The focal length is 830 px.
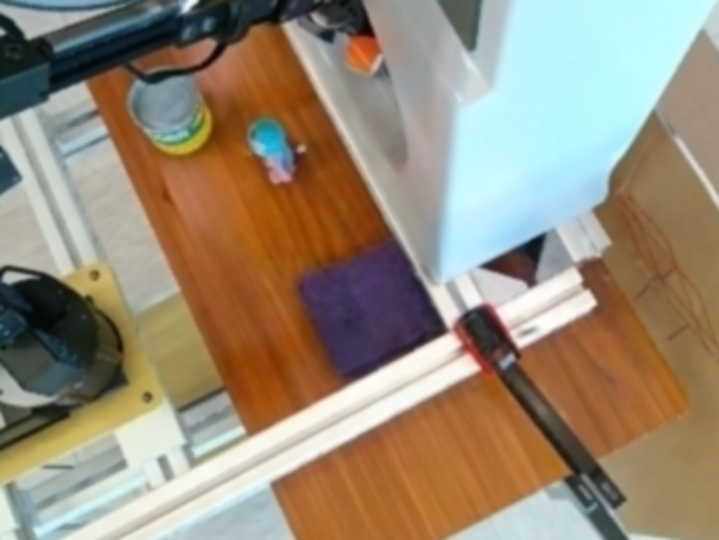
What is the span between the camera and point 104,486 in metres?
0.76

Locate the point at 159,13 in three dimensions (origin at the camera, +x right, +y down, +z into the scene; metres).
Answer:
(-0.104, -0.133, 0.444)

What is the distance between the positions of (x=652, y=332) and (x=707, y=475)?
181 mm

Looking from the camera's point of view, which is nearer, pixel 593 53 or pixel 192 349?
pixel 593 53

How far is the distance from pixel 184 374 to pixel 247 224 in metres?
0.65

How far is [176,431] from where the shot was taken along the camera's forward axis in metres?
0.70

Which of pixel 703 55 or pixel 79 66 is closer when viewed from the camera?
pixel 79 66

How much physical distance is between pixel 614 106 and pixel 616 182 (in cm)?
27.7

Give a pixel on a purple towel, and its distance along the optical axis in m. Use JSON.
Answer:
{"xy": [357, 319], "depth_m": 0.751}

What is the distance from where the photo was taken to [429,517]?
0.71 meters

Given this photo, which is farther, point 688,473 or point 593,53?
point 688,473

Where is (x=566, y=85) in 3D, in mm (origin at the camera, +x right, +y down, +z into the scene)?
(106, -95, 428)

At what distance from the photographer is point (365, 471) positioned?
73.0 cm

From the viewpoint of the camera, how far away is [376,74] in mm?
720

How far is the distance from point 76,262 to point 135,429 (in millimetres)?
172

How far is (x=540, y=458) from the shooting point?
72.2 centimetres

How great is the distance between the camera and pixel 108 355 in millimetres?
675

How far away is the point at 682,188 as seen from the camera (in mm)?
648
